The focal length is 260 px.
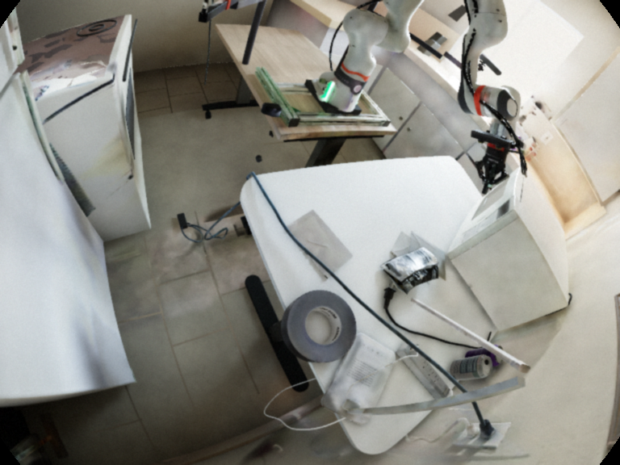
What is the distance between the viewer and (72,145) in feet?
1.838

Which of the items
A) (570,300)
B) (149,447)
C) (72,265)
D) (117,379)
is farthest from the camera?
(149,447)

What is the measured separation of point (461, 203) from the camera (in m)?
1.014

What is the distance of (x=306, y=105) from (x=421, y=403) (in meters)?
1.012

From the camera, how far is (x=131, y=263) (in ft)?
3.599

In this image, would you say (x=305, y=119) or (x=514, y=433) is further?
(x=305, y=119)

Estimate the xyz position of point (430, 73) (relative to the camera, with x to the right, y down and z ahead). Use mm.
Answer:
(906, -1191, 1515)

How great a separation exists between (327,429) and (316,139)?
108.2 cm

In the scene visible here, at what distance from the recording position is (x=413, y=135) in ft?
6.040

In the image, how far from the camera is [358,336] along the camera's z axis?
1.809 feet

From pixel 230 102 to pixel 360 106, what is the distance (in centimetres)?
115.6

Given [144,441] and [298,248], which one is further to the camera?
[144,441]

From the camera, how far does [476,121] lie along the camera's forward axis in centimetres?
135.2

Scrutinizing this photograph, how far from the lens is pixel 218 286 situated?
1.222 meters

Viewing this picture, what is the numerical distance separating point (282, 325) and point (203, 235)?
949mm

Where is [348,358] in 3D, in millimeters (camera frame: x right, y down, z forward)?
(85, 280, 517)

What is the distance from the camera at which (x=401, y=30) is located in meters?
0.599
